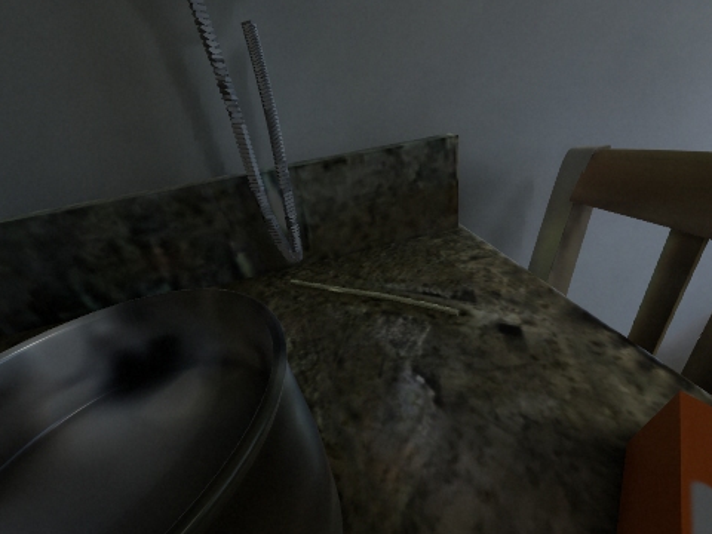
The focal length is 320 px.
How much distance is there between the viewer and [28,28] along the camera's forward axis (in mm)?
223

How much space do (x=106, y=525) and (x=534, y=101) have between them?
44.0 centimetres

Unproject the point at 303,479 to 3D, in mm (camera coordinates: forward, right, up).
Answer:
(99, -15, -61)

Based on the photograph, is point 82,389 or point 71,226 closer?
point 82,389

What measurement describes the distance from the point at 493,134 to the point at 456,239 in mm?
127

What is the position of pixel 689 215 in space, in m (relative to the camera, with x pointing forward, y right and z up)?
(0.252, 0.270, 0.043)

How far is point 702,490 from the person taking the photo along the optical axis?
0.328 feet

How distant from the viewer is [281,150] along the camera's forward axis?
10.50 inches

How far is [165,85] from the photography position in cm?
25.7

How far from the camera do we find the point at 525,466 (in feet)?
0.493

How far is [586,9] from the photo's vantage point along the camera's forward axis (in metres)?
0.299

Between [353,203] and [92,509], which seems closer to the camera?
[92,509]

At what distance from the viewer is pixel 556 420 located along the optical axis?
0.165 m

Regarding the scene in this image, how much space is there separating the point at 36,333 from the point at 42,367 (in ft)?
0.827

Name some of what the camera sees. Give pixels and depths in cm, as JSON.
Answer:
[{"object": "thin beige strand", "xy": [408, 301], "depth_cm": 25.4}, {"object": "wooden chair", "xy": [702, 184], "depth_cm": 24.2}]

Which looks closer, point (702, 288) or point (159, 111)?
point (159, 111)

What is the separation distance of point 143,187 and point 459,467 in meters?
0.325

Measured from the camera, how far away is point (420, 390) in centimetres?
19.1
